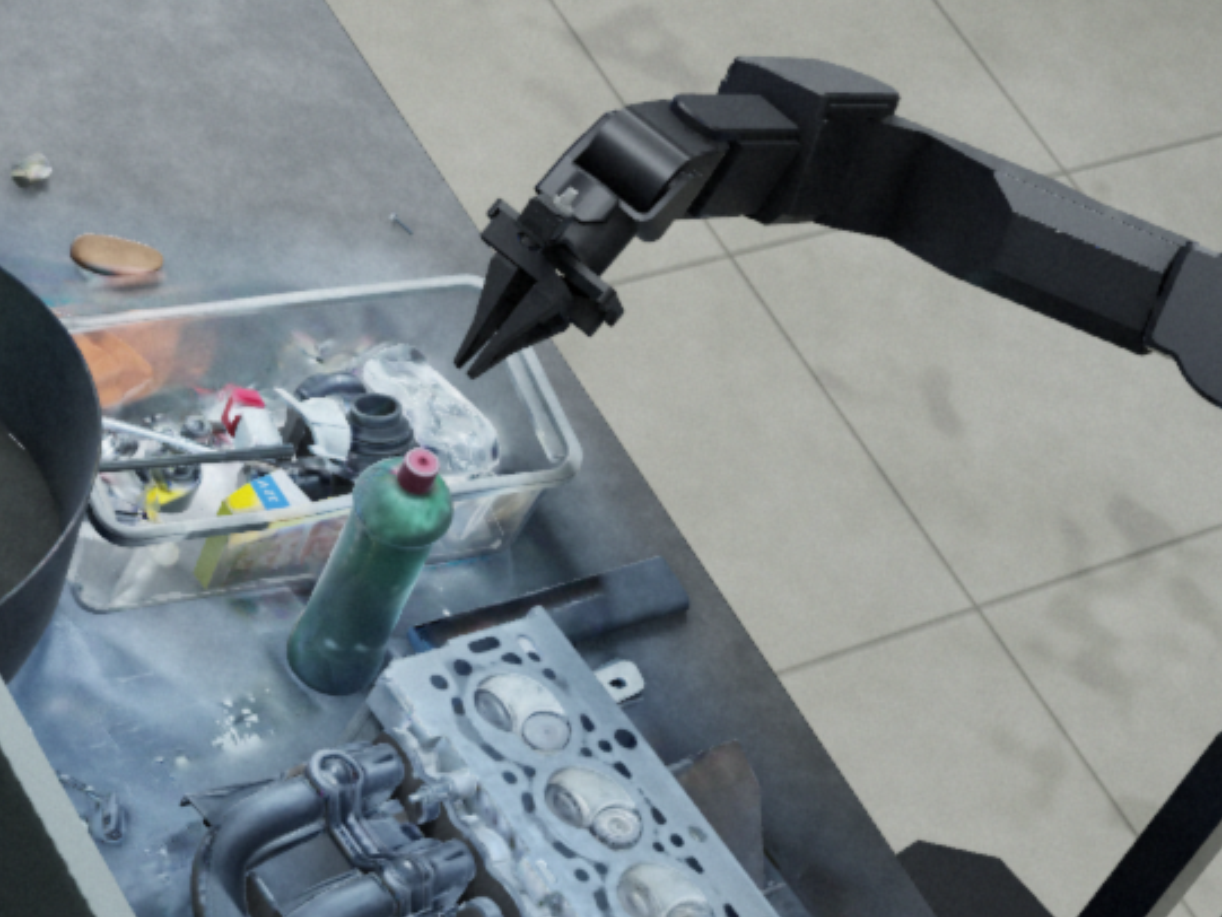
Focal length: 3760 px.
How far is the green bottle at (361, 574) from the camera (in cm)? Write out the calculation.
Real size ≈ 6.2 cm
Edges: (329, 559), (408, 598)
Size in pixels = sqrt((408 - 329)^2 + (598 - 559)^2) = 88 px
Depth = focal length * real size / size in pixels = 3760 * 6.2 / 88 = 264.9 cm
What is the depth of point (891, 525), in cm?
429.6
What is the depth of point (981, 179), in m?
2.726
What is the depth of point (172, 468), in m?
2.751
